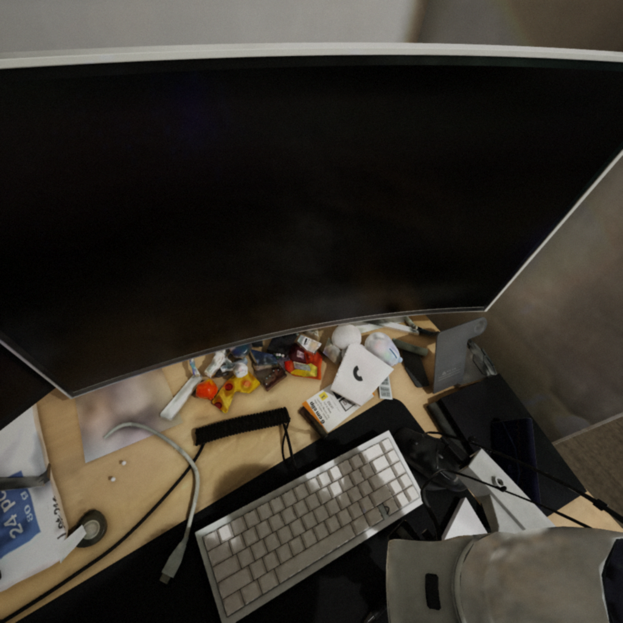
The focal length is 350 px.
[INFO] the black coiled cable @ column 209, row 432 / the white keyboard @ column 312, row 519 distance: 8.0 in
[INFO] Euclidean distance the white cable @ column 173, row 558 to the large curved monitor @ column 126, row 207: 17.9 in
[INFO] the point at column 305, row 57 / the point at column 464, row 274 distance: 16.4 in
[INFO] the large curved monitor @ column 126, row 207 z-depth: 12.6 in
